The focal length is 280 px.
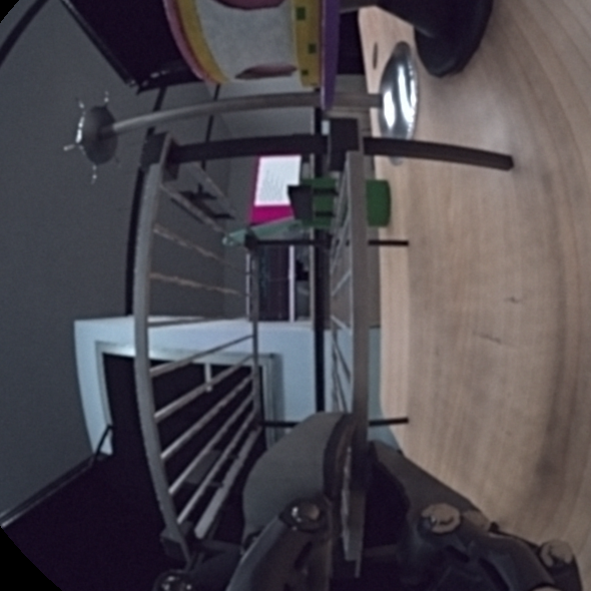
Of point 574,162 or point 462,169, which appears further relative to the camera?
point 462,169

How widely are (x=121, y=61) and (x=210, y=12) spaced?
1.58 metres

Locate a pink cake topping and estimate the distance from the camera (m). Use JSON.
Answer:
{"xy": [178, 31], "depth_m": 0.084}

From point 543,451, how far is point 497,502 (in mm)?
47

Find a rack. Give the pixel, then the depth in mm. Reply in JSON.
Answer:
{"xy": [349, 176], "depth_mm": 87}

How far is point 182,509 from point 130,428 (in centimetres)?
77.8

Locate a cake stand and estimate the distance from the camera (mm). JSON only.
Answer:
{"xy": [444, 21], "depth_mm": 92}

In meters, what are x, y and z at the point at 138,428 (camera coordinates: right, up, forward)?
(-0.996, -0.837, 1.475)

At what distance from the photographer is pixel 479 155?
3.46 inches

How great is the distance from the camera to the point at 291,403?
137.0cm

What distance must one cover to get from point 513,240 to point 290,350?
1.32m

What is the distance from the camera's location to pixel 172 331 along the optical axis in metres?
1.45

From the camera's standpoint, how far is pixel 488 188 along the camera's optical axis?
0.367 ft

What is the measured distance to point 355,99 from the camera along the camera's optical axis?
0.796ft

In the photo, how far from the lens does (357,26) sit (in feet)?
3.52

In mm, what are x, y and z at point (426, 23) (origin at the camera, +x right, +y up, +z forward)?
(75, 165, 101)

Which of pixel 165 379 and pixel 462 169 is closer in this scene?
pixel 462 169

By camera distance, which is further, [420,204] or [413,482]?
[420,204]

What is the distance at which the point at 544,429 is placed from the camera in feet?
0.23

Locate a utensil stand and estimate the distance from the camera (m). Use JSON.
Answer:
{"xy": [96, 123], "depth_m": 0.268}

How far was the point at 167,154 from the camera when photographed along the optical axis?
0.10 m
